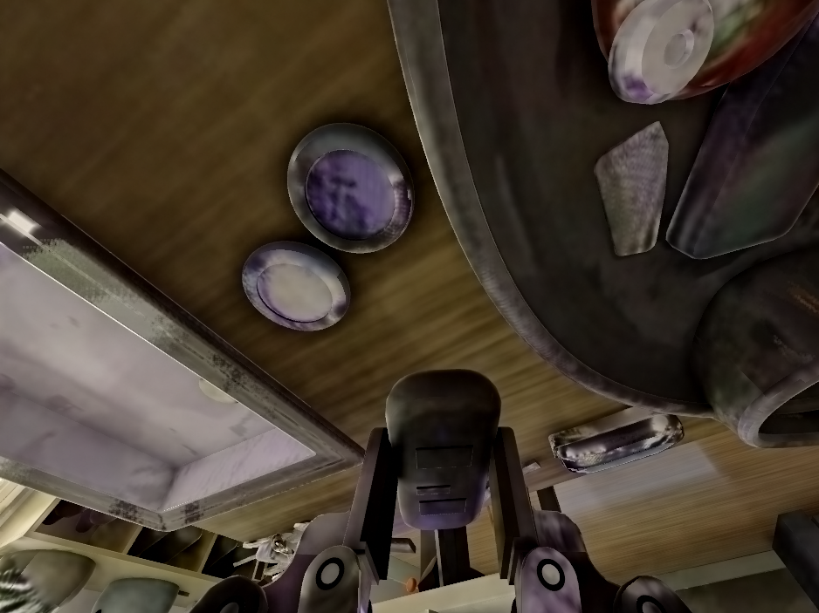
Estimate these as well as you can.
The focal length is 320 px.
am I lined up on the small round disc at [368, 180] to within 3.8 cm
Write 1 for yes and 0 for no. 0
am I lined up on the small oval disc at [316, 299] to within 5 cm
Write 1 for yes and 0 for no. 0
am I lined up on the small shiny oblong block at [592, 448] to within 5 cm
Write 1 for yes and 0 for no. 0
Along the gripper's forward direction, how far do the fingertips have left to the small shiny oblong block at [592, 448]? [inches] 1.7 in
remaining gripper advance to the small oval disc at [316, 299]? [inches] 1.0 in
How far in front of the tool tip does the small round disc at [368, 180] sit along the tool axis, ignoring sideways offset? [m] 0.023 m
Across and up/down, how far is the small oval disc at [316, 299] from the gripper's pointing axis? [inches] left 1.8 in, up 1.7 in
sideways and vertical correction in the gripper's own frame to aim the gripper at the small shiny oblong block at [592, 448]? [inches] right 3.3 in, down 2.3 in
